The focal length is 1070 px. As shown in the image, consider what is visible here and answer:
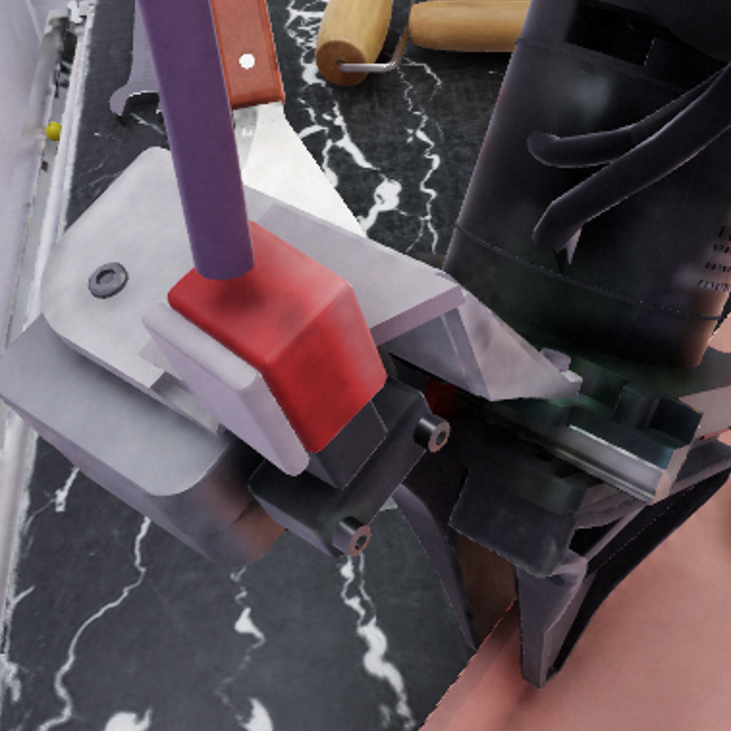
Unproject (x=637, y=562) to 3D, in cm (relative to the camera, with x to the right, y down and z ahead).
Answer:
(6.9, 5.0, 26.5)

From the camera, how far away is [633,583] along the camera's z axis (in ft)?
0.979

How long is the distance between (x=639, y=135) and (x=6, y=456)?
12.16 inches

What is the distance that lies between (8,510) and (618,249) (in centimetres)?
27.5

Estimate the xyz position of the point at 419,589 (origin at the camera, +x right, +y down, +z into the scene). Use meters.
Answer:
(0.017, 0.070, 0.332)

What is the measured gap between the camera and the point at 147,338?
0.146 m

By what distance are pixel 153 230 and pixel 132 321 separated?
1.6 cm

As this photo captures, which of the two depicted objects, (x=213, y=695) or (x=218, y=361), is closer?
(x=218, y=361)

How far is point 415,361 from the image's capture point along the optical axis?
164mm

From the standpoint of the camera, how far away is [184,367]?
122mm

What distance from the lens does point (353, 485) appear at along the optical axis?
5.44 inches

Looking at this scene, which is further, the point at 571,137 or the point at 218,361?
the point at 571,137

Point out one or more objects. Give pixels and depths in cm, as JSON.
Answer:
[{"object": "wooden dough roller", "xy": [344, 41], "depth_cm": 51.2}]

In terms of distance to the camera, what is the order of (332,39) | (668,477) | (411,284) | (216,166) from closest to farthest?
(216,166) → (411,284) → (668,477) → (332,39)

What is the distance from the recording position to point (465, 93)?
0.516 metres

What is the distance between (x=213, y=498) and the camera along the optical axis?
0.459 ft

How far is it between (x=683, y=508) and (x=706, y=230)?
0.091 metres

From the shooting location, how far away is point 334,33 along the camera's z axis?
515 millimetres
